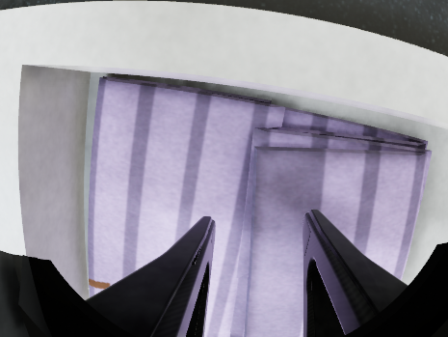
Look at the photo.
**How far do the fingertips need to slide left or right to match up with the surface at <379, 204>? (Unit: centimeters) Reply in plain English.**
In the left-right direction, the surface at <379, 204> is displaced from the claw by 5.8 centimetres right.

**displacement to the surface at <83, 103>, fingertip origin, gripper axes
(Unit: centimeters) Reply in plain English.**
The hand-frame displacement from the fingertips to the surface at <83, 103> is 8.6 centimetres left, 3.0 centimetres up and 5.1 centimetres forward.

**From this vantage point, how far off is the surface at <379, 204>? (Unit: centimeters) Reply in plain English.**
From where the picture was taken, the surface at <379, 204> is about 12.7 centimetres away.

